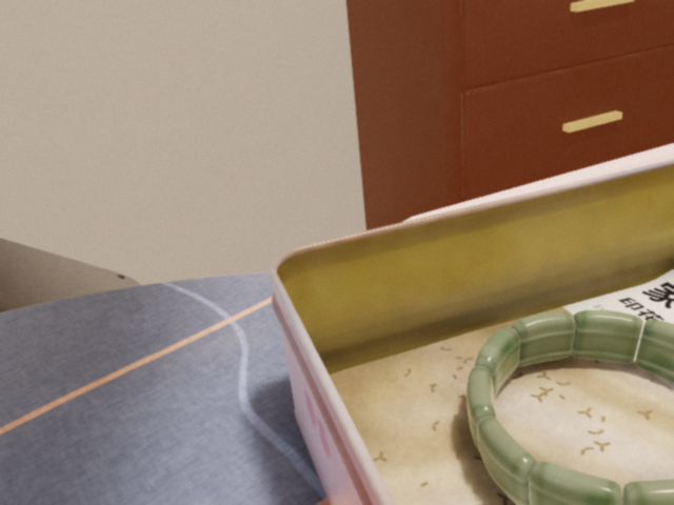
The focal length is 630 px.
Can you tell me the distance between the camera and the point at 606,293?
0.712 feet

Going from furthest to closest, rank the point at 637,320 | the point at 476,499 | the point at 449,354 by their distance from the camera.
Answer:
the point at 449,354, the point at 637,320, the point at 476,499

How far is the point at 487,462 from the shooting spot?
148 mm

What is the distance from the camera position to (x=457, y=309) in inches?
7.87

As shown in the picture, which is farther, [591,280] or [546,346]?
[591,280]

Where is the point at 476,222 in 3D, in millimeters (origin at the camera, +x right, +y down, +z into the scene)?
(41, -9, 188)

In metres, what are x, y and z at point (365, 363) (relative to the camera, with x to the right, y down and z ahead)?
(0.009, 0.035, 0.197)

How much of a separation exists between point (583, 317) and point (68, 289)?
2.605ft

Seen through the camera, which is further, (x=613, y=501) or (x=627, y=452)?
(x=627, y=452)

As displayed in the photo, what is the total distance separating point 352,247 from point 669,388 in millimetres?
95

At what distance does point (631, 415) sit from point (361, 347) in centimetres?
7.6

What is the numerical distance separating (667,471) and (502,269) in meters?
0.073

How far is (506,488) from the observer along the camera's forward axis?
143 mm

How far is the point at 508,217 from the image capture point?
191 millimetres

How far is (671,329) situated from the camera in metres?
0.169

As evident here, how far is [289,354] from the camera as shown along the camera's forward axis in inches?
6.54

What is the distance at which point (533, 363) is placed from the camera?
0.602 feet
